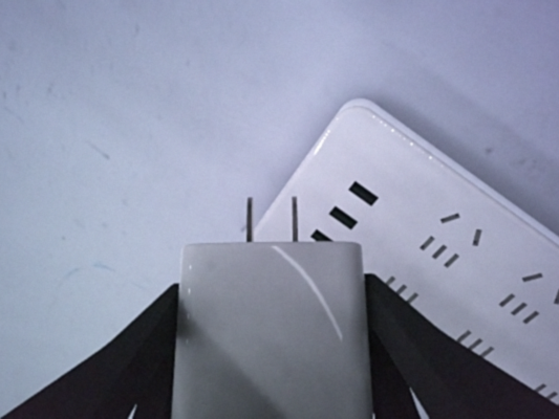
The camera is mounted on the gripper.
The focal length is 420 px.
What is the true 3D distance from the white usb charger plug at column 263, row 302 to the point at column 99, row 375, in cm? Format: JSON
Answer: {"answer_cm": 4.0}
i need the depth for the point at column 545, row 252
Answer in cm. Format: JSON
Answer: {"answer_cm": 16.7}
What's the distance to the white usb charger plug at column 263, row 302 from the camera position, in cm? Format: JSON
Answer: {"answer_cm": 9.9}
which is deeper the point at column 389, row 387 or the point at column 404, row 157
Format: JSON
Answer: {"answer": "point at column 404, row 157"}
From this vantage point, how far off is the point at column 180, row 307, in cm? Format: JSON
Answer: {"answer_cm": 10.3}
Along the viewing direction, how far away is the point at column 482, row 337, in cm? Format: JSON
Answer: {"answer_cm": 18.7}
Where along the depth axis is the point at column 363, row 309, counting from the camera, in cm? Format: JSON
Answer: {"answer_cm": 10.1}
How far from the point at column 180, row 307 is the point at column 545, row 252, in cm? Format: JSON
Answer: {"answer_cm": 14.6}
